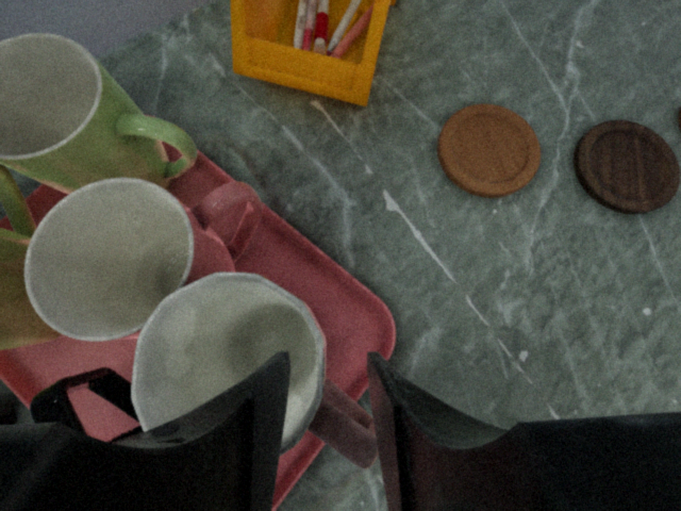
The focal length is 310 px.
I need to move sideways to line up with the spot at pixel 339,84, and the move is 12 mm right.
Along where the gripper points, the separation between its tips and the white pen at 341,29 is 293 mm.
In the gripper's forward direction, the gap from the tips to the pen at 306,35 measures 282 mm.
The hand is nearer to either the brown wooden coaster at 481,160 or the pink cup at 98,287, and that one is the pink cup.
